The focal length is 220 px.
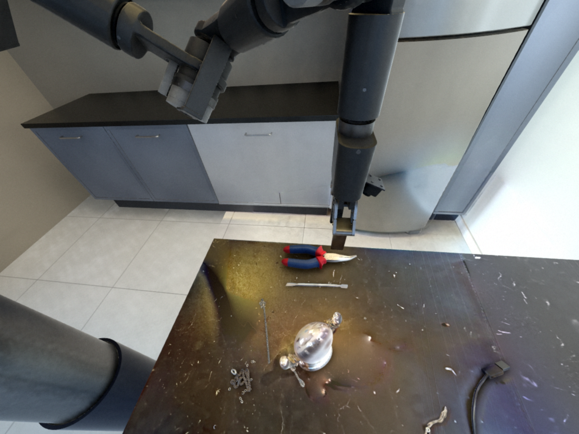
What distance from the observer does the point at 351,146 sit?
9.71 inches

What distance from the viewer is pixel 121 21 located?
32.8cm

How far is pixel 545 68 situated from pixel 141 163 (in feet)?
7.632

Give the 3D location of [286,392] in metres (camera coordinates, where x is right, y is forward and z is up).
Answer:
(-0.004, 0.337, -0.267)

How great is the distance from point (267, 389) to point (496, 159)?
164.6 centimetres

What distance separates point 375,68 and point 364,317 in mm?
381

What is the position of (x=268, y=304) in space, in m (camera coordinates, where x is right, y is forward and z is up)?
(-0.040, 0.435, -0.172)

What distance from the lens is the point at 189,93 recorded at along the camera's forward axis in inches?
14.16

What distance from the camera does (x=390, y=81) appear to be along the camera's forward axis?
3.234ft

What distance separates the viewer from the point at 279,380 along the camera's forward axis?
1.143 ft

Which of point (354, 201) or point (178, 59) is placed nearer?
point (354, 201)

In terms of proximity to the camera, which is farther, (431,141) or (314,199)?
(314,199)

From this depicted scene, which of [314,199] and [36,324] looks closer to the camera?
[36,324]

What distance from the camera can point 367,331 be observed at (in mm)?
388

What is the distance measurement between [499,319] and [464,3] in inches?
40.80

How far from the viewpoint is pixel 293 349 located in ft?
1.239

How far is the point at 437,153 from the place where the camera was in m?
1.187
